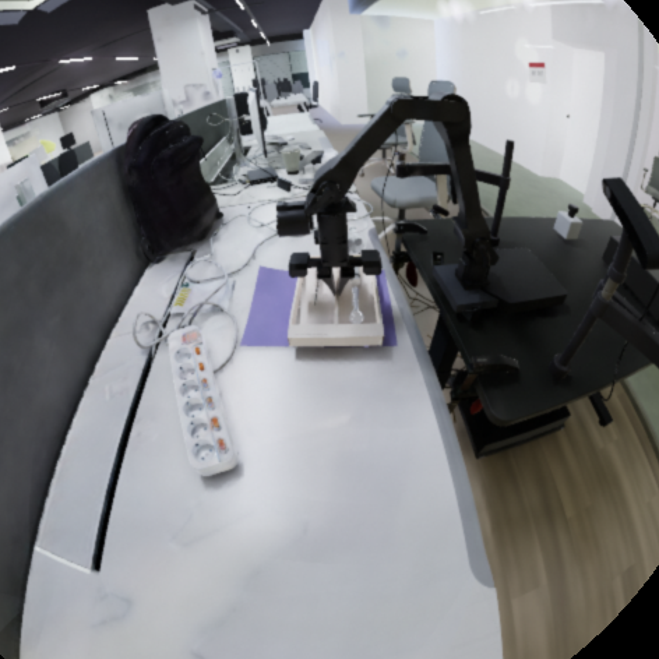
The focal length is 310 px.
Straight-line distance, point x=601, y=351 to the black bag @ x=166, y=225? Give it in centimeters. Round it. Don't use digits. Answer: One hundred twenty-six centimetres
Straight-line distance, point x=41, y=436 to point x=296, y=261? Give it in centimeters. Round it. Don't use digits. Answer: Sixty-four centimetres
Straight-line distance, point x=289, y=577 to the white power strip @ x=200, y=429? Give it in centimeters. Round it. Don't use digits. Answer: Twenty-eight centimetres
